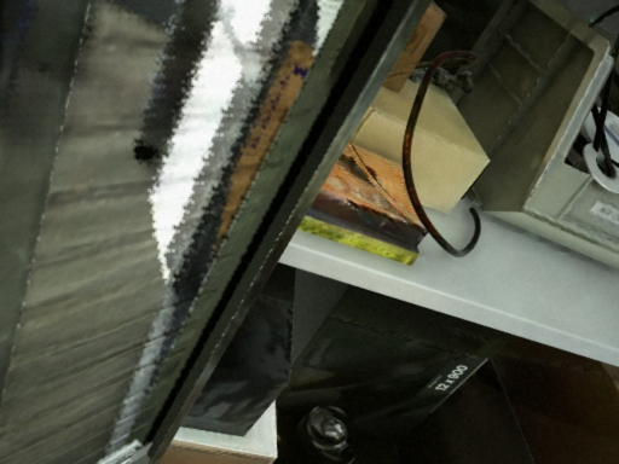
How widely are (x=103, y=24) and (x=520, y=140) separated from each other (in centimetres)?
44.6

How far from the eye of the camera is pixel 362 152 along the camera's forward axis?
0.42m

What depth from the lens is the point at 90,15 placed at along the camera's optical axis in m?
0.13

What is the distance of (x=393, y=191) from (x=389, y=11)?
0.19 m

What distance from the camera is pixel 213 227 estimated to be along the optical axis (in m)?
0.24

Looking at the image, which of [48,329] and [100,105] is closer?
[100,105]

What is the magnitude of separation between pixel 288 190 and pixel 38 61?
15.0 cm

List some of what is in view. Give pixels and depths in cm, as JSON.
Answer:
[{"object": "black cord", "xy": [416, 108], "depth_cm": 32.8}]

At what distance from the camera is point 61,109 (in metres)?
0.14

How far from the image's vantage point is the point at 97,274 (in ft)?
0.68

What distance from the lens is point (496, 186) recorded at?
0.51 meters

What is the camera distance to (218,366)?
0.41 m

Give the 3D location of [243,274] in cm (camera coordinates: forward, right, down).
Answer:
(30.2, -3.8, 2.5)

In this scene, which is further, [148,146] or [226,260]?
[226,260]

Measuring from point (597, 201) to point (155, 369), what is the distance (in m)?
0.39

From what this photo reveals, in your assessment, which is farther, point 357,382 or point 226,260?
point 357,382

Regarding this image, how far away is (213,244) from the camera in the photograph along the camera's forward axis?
0.25m

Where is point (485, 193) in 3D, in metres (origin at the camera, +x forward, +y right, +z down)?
(0.524, 0.174, -0.038)
